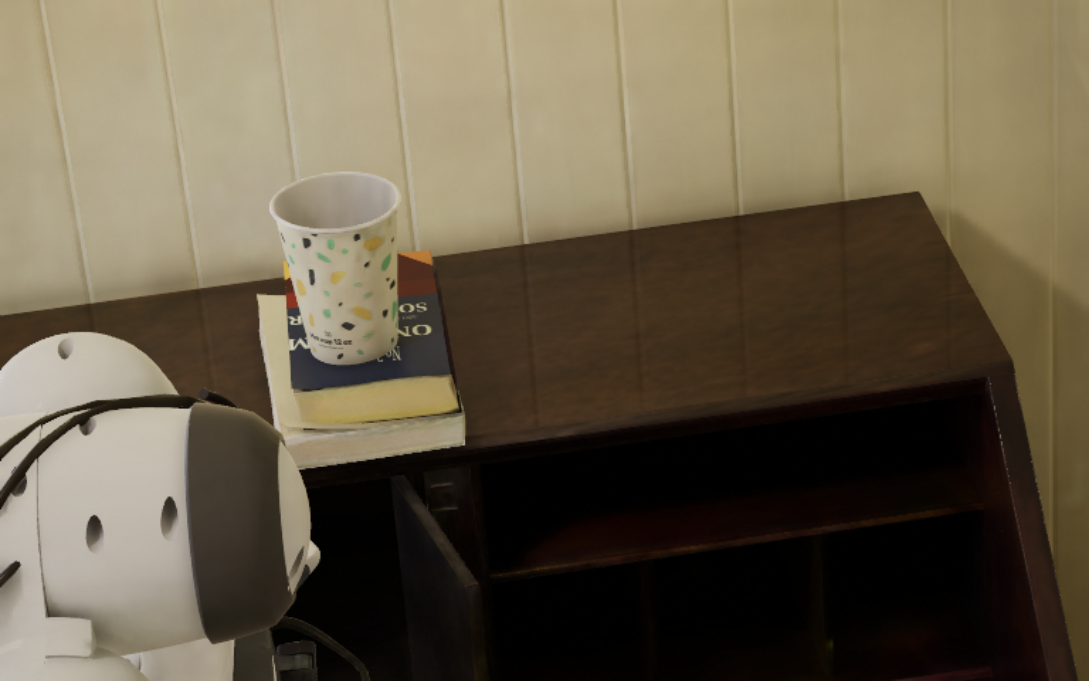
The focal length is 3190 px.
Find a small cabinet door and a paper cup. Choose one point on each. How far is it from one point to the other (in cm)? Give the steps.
Small cabinet door: at (441, 609), depth ≈ 214.3 cm
Paper cup: at (356, 319), depth ≈ 214.1 cm
Difference across the image ≈ 20.2 cm
Depth difference = 214.3 - 214.1 = 0.2 cm
Straight-line distance = √(difference across the image² + depth difference²) = √(20.2² + 0.2²) = 20.2 cm
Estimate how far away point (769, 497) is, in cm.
230.0
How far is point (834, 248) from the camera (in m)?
2.369
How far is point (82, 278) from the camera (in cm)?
240.3
